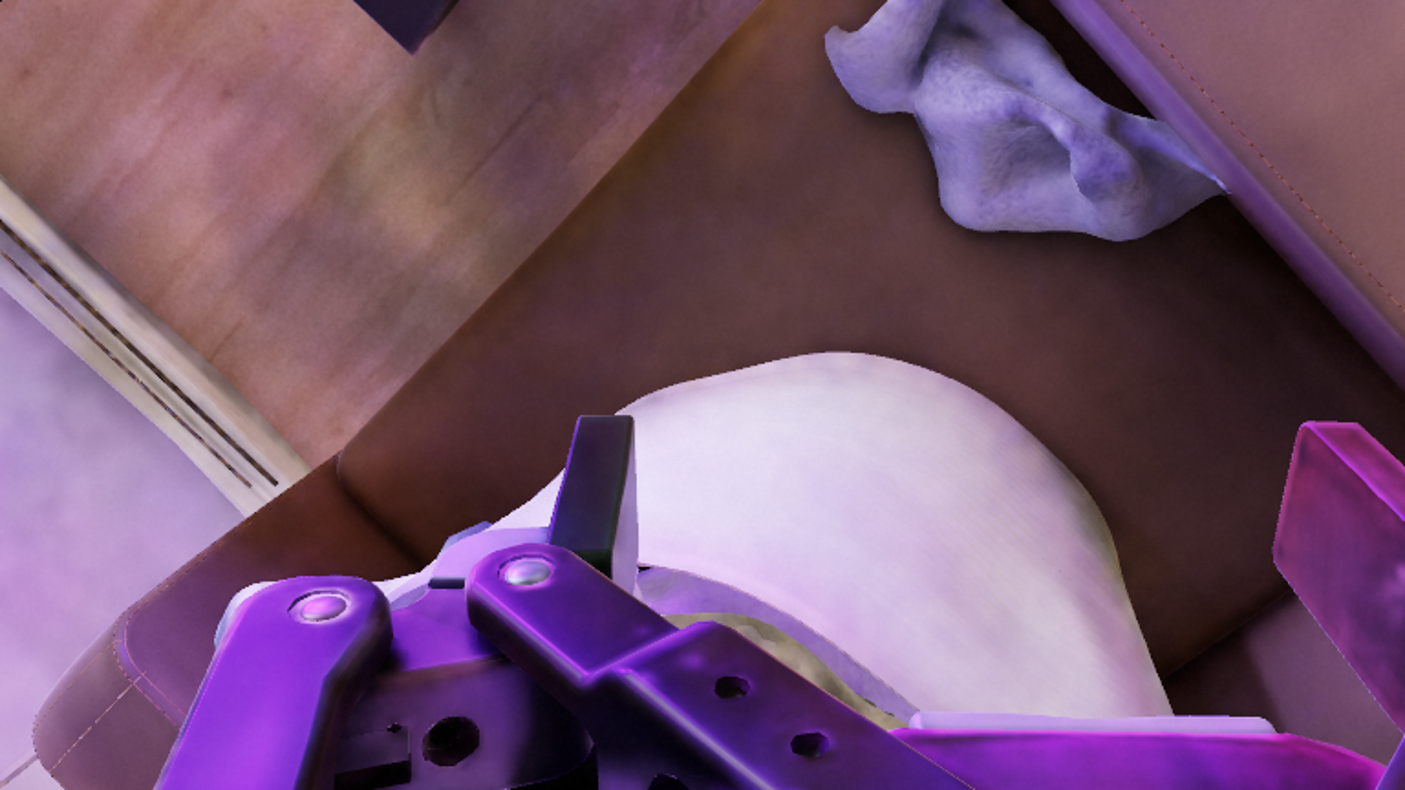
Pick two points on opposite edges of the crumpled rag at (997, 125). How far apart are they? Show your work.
Physical span ≈ 19.0 cm
Edges: (863, 25), (1145, 235)
Span in pixels = sqrt((1145 - 863)^2 + (235 - 25)^2) = 352 px
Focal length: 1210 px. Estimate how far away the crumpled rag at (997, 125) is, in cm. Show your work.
Depth = focal length * physical span / span in pixels = 1210 * 19.0 / 352 = 65.3 cm
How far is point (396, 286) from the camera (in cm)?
129.2
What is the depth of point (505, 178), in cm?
123.4
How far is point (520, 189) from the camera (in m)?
1.235
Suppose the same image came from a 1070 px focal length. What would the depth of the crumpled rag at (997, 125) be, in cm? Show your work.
Depth = focal length * physical span / span in pixels = 1070 * 19.0 / 352 = 57.8 cm
